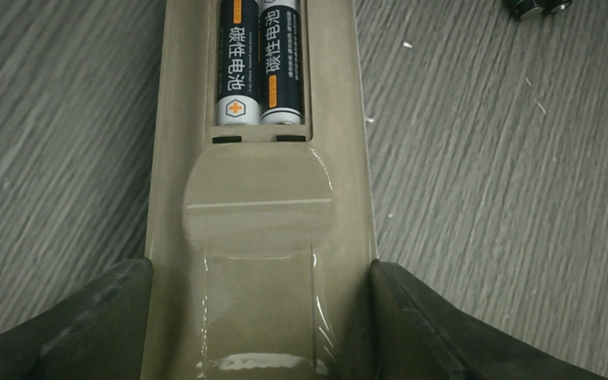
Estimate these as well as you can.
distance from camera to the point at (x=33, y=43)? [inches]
7.6 in

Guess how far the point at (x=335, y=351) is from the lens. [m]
0.128 m

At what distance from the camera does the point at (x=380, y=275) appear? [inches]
5.1 in

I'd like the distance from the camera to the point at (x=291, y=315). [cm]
12.9 cm

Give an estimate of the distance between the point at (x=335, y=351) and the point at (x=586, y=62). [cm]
18.8 cm

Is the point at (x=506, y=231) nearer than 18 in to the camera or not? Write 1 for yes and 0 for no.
1

